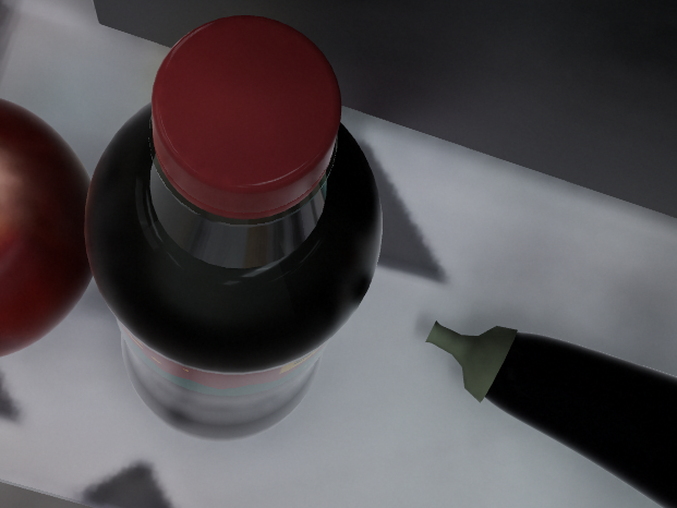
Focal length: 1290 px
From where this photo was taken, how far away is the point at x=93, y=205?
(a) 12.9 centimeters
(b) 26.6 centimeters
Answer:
b
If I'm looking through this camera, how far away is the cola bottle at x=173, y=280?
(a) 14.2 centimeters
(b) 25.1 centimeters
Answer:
b
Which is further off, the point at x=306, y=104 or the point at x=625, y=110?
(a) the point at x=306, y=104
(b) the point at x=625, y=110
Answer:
b
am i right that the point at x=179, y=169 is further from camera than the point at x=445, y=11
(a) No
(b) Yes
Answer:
a
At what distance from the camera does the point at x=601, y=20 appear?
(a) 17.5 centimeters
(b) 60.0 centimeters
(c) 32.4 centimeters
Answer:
c
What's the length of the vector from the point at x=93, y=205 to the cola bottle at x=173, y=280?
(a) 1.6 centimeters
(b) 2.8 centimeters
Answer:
b
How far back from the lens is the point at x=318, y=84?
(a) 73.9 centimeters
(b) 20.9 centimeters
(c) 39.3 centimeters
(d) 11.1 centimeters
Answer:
b
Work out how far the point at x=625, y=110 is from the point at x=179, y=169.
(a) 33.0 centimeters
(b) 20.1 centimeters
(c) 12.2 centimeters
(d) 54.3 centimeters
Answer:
b
